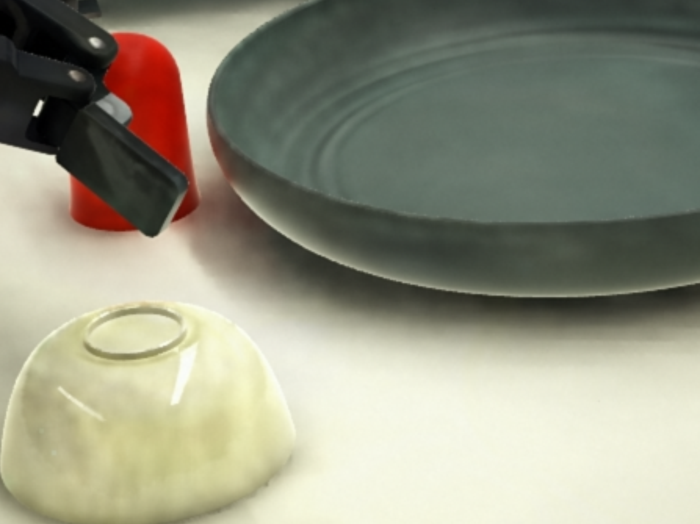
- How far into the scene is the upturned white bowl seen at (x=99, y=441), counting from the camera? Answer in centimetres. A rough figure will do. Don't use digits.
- sixty-one centimetres
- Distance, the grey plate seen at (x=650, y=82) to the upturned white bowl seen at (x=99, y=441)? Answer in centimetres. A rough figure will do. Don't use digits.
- thirty-two centimetres
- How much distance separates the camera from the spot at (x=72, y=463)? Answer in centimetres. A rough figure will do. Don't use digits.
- sixty-one centimetres
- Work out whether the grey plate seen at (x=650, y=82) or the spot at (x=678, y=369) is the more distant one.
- the grey plate seen at (x=650, y=82)
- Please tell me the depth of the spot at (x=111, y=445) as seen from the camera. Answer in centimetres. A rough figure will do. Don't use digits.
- sixty-one centimetres
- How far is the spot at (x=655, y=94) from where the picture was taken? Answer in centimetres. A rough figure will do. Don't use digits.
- eighty-three centimetres
